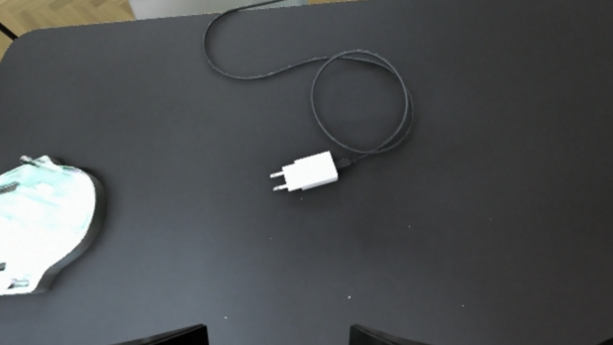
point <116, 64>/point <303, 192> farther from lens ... Point <116, 64>
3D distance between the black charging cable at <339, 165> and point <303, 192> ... 0.060m
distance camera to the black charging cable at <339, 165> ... 0.371m
